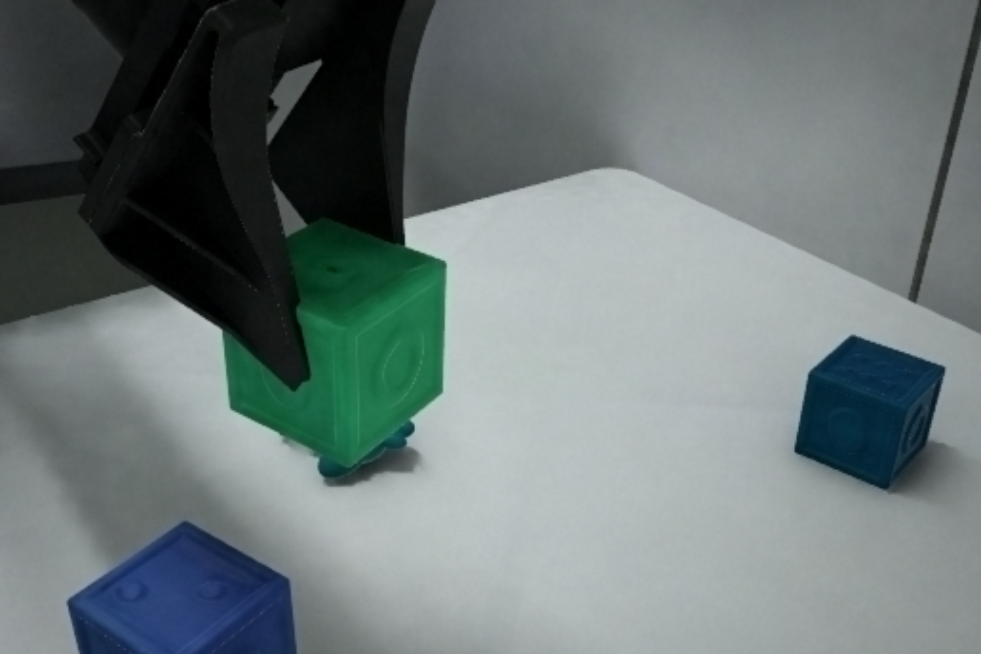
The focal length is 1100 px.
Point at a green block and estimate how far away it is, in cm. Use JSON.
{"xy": [339, 289], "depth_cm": 34.4}
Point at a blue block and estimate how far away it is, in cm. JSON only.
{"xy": [884, 430], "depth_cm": 57.2}
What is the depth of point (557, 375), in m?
0.689
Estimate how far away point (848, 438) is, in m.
0.587
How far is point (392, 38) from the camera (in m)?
0.338
